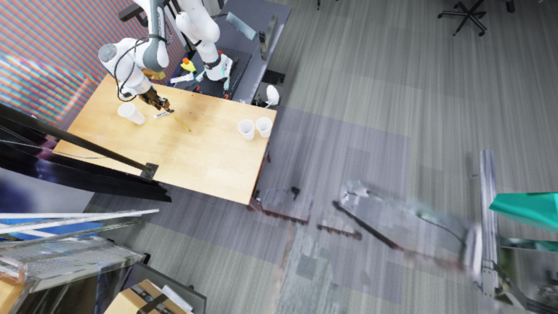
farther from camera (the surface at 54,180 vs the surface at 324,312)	The surface at 324,312
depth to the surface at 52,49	45.4 in
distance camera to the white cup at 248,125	42.2 in
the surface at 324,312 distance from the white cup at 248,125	64.1 in
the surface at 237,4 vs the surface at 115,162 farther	The surface at 237,4
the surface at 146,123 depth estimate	45.1 in
